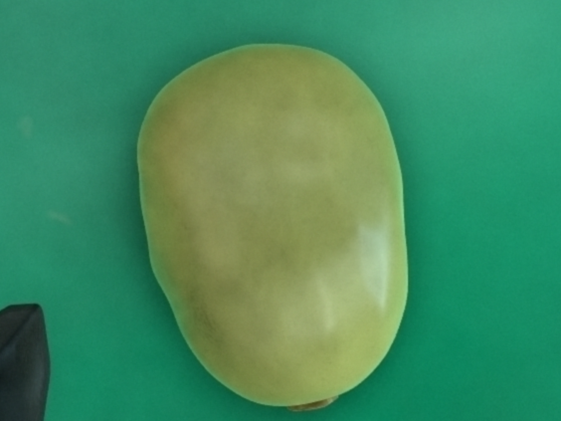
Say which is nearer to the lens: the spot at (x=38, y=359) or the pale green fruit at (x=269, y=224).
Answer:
spot at (x=38, y=359)
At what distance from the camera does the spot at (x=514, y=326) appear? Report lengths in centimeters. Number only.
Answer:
16.9
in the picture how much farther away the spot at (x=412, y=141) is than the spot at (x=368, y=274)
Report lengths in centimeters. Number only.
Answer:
4.1
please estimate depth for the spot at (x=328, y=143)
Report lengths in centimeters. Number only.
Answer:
12.7
